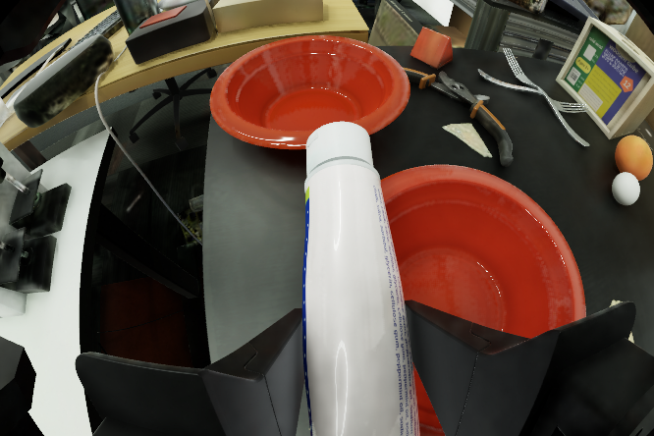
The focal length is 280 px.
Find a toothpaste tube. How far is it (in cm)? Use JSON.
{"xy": [354, 262], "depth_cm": 8.7}
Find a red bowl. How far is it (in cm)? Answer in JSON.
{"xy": [295, 96], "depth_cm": 28.0}
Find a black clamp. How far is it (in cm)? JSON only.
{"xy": [48, 203], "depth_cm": 29.9}
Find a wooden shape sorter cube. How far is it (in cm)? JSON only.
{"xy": [598, 60], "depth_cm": 24.9}
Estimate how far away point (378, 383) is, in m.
0.072
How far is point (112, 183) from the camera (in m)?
1.118
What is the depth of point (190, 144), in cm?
121.4
